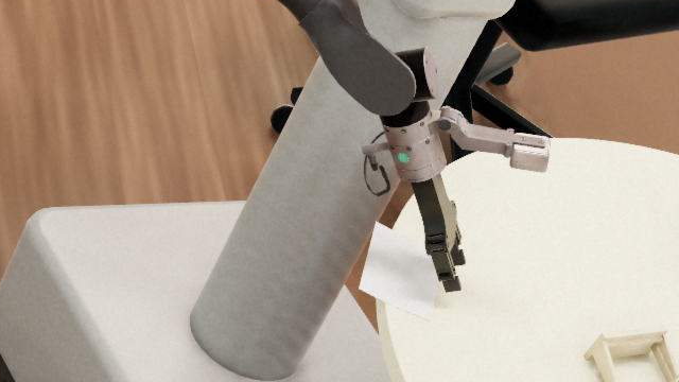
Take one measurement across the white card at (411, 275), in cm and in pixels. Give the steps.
True size ≈ 9.0 cm
Edge pixels: (367, 255), (438, 287)
Size in pixels = √((438 - 367)² + (287 - 255)²) = 78 px
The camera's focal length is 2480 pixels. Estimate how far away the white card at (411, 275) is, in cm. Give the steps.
Distance from the camera = focal length · true size / size in pixels = 2480 · 9.0 / 78 = 286.2 cm
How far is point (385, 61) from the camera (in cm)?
266.9
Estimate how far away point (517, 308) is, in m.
2.894
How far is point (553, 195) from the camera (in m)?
3.121
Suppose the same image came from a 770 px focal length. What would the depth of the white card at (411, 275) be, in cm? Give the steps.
Distance from the camera = focal length · true size / size in pixels = 770 · 9.0 / 78 = 88.8 cm
